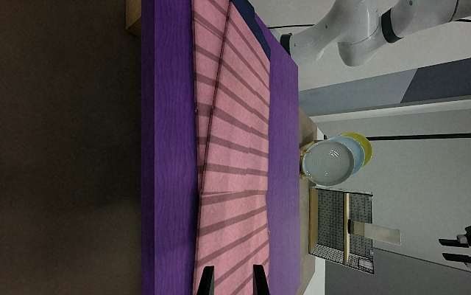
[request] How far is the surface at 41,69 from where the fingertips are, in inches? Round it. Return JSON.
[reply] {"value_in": 9}
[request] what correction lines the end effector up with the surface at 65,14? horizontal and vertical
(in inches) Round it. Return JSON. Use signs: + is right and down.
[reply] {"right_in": -6, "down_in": -8}
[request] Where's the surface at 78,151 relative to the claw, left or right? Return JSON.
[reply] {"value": "left"}
